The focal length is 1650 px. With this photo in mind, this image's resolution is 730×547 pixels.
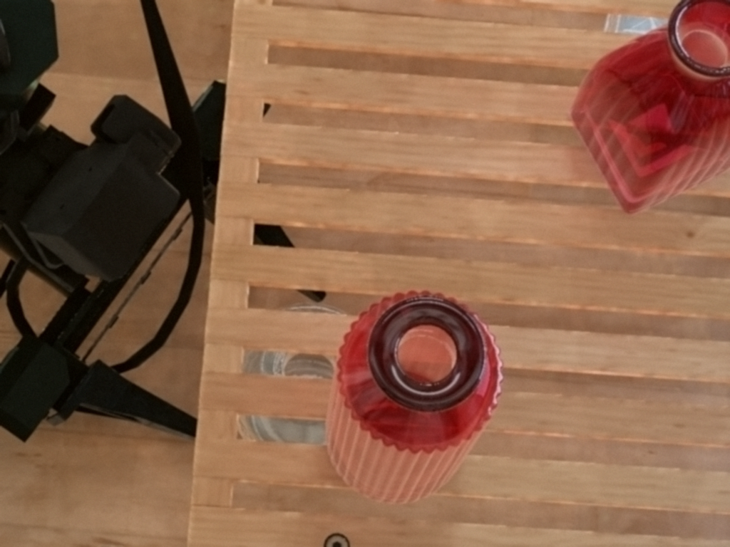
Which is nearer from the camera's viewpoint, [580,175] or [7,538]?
[580,175]

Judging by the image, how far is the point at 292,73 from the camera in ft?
2.20

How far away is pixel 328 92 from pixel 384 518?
17.4cm

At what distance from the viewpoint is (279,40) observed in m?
0.67

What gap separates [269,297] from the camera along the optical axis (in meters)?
0.82

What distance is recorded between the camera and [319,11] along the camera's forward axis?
0.68 metres

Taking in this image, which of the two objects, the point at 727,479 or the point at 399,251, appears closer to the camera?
the point at 727,479

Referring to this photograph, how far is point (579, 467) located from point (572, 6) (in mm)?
194

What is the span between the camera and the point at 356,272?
0.65m

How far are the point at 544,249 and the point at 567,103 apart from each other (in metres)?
0.17

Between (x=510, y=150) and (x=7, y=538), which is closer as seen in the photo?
(x=510, y=150)

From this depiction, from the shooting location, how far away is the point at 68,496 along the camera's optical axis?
783 mm

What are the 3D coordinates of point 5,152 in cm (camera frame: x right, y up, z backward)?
(-15.4, 5.2, -70.6)

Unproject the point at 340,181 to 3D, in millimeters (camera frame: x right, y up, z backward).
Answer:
(-13, 47, -837)

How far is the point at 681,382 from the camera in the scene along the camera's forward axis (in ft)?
2.68

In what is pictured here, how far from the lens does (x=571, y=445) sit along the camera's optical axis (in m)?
0.80

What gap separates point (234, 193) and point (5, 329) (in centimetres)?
20.4
